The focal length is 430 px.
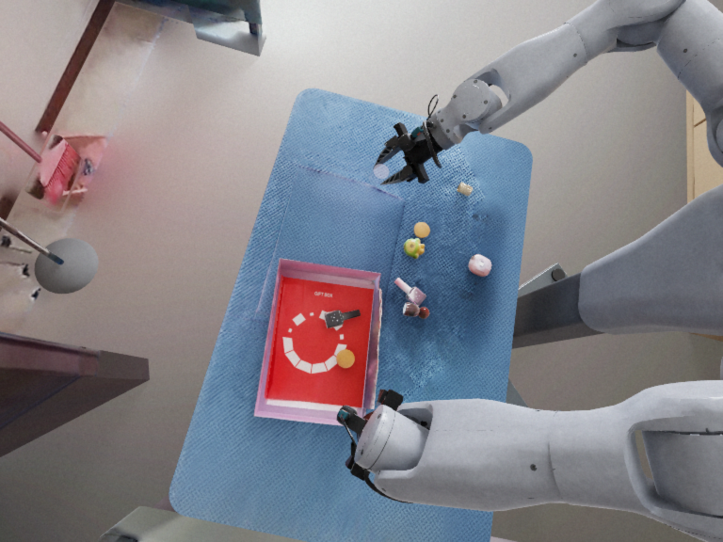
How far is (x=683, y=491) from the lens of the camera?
33.3 cm

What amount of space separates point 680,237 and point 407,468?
1.833 feet

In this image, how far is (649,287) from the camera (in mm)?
712

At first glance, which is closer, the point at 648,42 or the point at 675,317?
the point at 675,317

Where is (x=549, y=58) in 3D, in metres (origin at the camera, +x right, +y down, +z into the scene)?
(0.331, -0.375, 0.752)

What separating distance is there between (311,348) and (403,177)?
1.380 ft

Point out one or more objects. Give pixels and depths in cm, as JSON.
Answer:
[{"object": "open cardboard box", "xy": [370, 383], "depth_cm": 90.7}, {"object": "black nail polish bottle", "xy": [337, 317], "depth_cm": 93.6}]

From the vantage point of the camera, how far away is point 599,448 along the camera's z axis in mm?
361

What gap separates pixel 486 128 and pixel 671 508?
66.3 cm

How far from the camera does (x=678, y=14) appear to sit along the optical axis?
2.213ft

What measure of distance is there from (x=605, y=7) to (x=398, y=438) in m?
0.775

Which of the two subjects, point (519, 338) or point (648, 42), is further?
point (519, 338)

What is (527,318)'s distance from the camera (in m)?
1.126

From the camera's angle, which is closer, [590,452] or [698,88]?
[590,452]

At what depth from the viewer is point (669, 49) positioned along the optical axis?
2.269 feet

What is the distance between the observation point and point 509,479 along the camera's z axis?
0.400 metres

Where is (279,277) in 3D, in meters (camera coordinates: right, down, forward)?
(-0.186, 0.014, 0.964)

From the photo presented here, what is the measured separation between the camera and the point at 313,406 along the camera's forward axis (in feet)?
2.953
